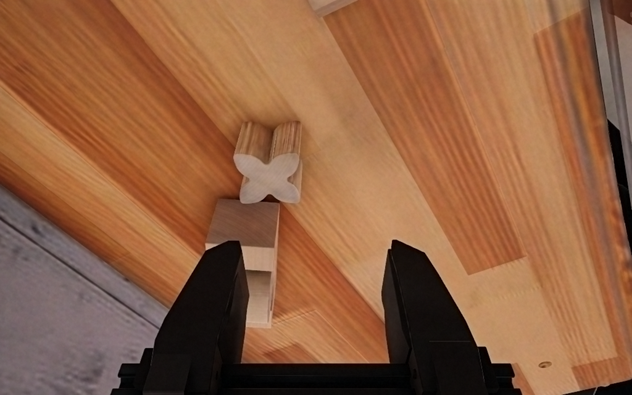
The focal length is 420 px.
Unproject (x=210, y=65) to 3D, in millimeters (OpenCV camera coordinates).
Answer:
(-39, -49, 158)

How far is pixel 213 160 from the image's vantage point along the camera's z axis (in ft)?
0.611

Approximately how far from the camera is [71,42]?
15.3cm

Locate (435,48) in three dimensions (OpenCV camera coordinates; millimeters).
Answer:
(43, -54, 153)

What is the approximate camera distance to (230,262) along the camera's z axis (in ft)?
0.406

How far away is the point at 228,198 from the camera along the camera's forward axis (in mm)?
200

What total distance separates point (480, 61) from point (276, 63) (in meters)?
0.076

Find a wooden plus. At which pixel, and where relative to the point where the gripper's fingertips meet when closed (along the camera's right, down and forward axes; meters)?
(257, 150), offset (-0.022, -0.040, 0.019)

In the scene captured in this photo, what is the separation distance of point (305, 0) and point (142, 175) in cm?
10.6

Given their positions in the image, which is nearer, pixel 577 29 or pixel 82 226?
pixel 577 29

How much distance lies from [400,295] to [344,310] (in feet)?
0.480

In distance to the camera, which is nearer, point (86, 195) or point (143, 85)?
point (143, 85)

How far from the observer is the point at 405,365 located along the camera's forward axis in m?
0.107

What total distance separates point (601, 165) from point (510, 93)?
0.197 feet

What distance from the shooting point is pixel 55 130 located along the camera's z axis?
177mm

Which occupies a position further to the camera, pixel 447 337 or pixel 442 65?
pixel 442 65

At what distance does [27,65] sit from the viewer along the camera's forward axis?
0.159 meters

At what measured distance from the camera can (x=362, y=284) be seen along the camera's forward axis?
0.241 m
